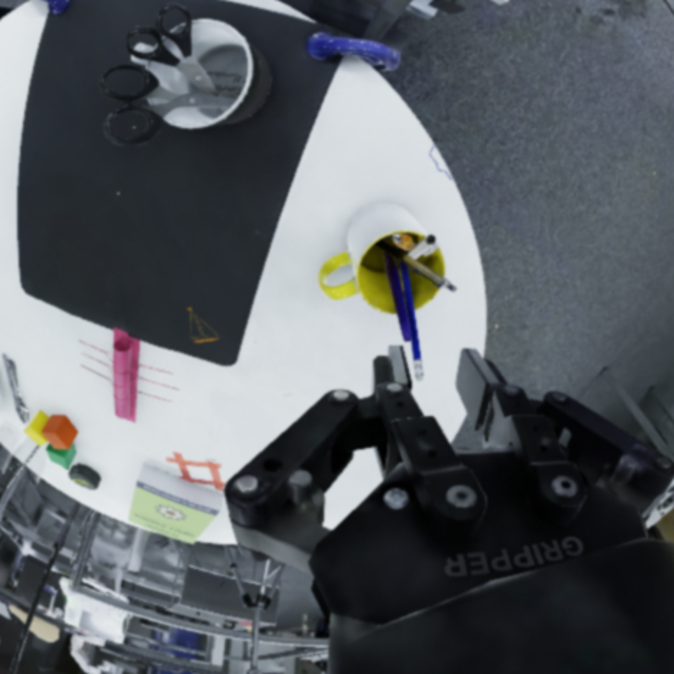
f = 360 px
Report the horizontal and vertical correction that brings the gripper in line with the scissors at pixel (147, 91).
About 190 mm to the left and 165 mm up.
alignment move for the spot at (95, 198)?
Move 347 mm to the left and 95 mm up to align with the spot at (95, 198).
After a 100 mm push forward along its pointing axis, is the end effector still shy of the scissors at pixel (147, 91)?
no
how much do i slide the jaws over and up or down so they're lined up on the spot at (360, 149)
The move is 35 mm to the left and 125 mm up.
Distance, please: fingertips to the blue pencil.
160 mm from the fingertips.
Tell me how far the end effector's fingertips are from the spot at (190, 270).
About 330 mm straight-line.
